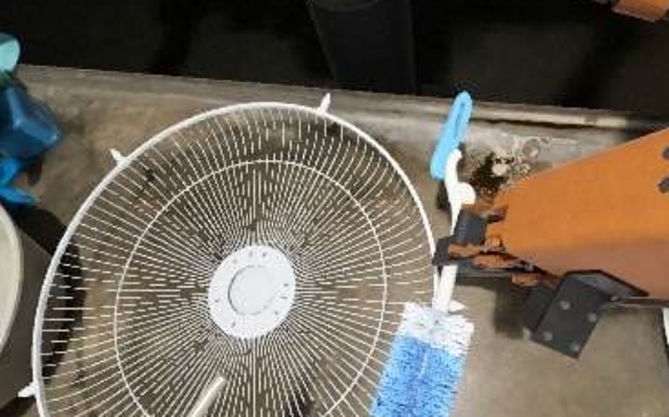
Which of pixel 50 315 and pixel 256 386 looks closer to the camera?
pixel 256 386

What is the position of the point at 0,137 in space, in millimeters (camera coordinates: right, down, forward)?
(-468, -102, 603)

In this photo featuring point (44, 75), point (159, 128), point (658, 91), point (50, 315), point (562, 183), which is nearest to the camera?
point (562, 183)

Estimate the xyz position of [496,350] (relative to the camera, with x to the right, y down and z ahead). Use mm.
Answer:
(166, 144, 404)

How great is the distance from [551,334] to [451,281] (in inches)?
4.68

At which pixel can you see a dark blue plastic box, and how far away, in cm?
[13,128], 60.3 cm

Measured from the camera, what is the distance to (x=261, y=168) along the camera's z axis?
1.794 feet

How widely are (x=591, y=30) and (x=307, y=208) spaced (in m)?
1.646

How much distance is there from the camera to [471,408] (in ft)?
1.287

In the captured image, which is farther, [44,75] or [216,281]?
[44,75]

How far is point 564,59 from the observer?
1.513 meters

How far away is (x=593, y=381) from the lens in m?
0.374

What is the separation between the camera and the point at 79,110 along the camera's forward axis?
0.664m

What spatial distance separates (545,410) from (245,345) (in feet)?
1.025

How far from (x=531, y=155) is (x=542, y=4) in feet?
5.110

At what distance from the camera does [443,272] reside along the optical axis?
30.0 cm

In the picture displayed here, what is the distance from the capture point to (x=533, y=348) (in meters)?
0.396

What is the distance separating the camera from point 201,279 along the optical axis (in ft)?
1.674
